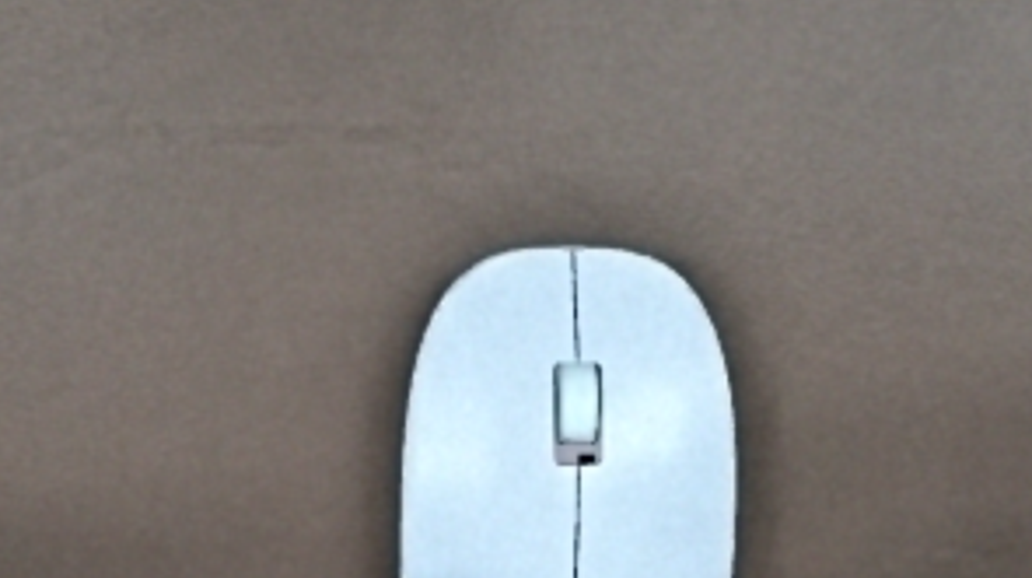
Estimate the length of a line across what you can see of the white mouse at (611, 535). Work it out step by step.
Physical size ~ 6.0 cm
Edges: (402, 535), (734, 535)
Size in pixels = 734 - 402 = 332 px
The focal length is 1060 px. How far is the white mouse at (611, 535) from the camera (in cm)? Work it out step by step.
Depth = focal length * physical size / size in pixels = 1060 * 6.0 / 332 = 19.2 cm
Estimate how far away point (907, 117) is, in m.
0.196
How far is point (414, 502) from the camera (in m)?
0.181
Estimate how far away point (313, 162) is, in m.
0.197
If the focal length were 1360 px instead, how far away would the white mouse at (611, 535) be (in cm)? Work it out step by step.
Depth = focal length * physical size / size in pixels = 1360 * 6.0 / 332 = 24.6 cm
